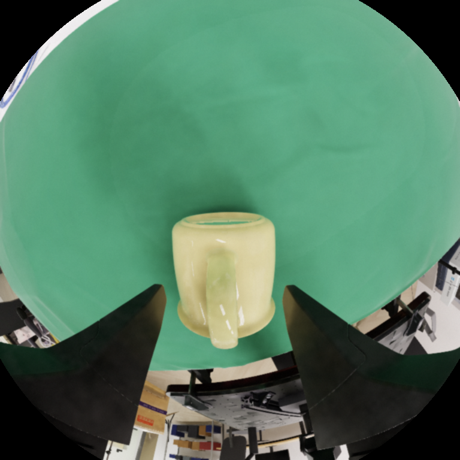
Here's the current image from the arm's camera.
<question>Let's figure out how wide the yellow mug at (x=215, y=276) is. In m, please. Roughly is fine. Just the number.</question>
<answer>0.08</answer>
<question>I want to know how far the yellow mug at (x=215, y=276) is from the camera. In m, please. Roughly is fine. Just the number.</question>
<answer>0.09</answer>
